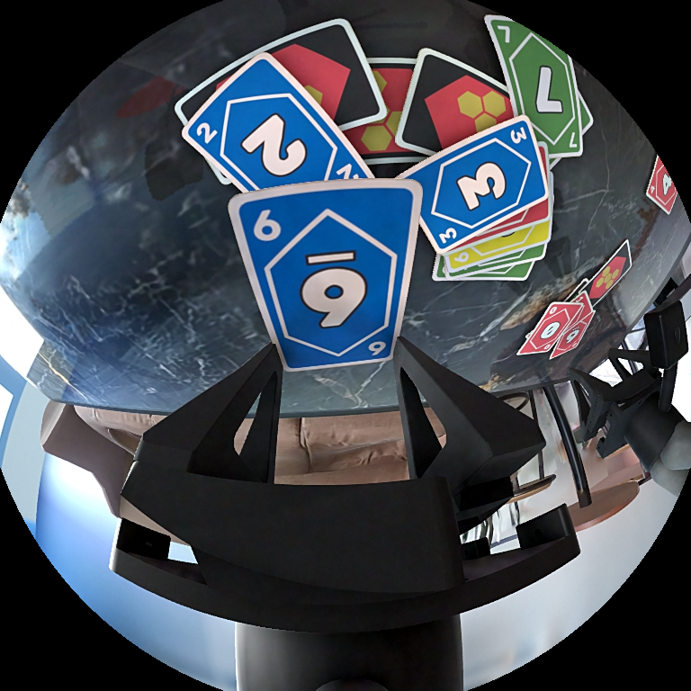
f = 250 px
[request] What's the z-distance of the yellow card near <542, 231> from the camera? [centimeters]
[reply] 12.2 cm.
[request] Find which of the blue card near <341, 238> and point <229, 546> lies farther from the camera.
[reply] The blue card near <341, 238>.
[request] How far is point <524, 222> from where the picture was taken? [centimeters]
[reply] 11.7 cm.
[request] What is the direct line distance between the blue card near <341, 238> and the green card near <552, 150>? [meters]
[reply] 0.143 m.
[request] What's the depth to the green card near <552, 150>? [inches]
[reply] 3.0 in.
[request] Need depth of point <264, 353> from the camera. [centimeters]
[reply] 9.5 cm.
